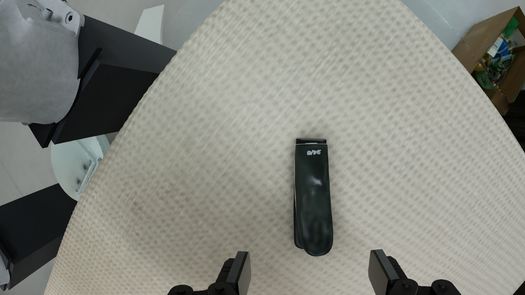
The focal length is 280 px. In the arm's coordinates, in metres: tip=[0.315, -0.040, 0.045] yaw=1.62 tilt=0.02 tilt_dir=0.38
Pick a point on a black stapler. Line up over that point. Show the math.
Black stapler: pixel (307, 151)
Going straight down, the gripper lands at: (305, 211)
Error right in the image ≈ 0.003 m
Error up in the image ≈ 0.056 m
Image right, in the arm's axes = (cos(yaw), sin(yaw)) = (cos(1.62), sin(1.62)) = (-0.049, 0.999)
Image up, in the arm's axes = (-sin(yaw), cos(yaw)) = (-0.999, -0.049)
Move = error right × image right + error up × image up = 0.003 × (-0.049, 0.999) + 0.056 × (-0.999, -0.049) = (-0.056, 0.000) m
Target = tip + move = (0.315, -0.040) + (-0.056, 0.000) = (0.259, -0.040) m
Distance to move = √((-0.056)² + 0.000²) = 0.056 m
Already lined up (within 0.02 m)? 0.056 ≥ 0.02, so no
